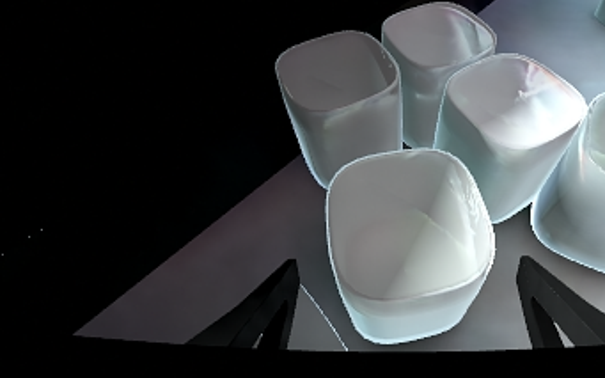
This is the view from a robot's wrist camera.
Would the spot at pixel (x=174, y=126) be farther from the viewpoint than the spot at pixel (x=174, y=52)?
yes
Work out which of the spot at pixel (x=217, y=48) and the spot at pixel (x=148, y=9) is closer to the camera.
Closer: the spot at pixel (x=148, y=9)
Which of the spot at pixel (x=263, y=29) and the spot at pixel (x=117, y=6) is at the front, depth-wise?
The spot at pixel (x=117, y=6) is closer.
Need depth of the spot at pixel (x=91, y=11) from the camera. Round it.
About 98 cm.
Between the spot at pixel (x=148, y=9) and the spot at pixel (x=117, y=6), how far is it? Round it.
Close to 7 cm.
